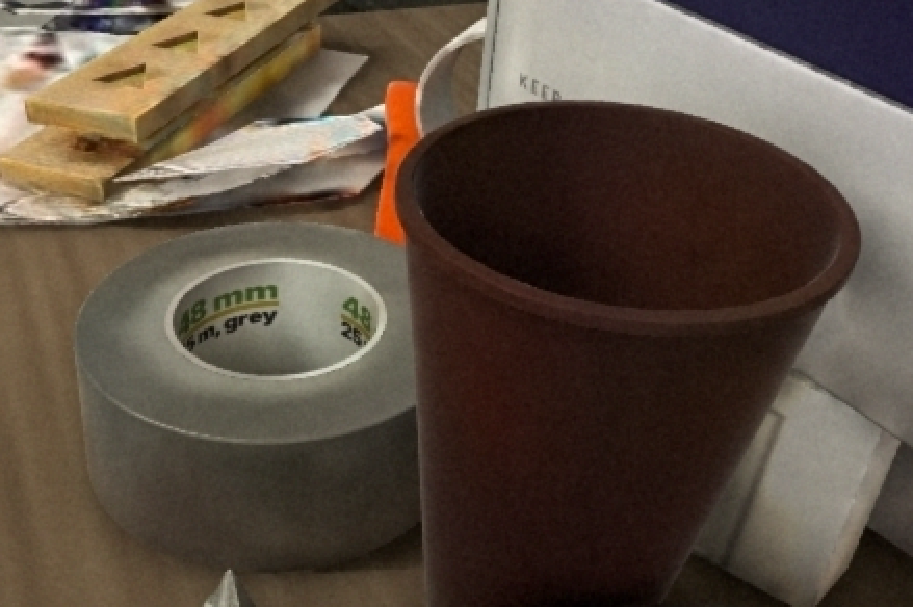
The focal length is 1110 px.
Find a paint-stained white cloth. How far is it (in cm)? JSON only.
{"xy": [254, 140], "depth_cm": 47.7}
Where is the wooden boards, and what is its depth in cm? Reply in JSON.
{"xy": [134, 119], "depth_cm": 43.9}
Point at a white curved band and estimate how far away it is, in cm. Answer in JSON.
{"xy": [439, 88], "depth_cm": 46.9}
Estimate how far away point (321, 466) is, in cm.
28.9
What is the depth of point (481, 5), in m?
0.717
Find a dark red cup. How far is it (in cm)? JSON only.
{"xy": [658, 287], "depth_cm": 26.6}
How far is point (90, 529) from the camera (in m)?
0.318
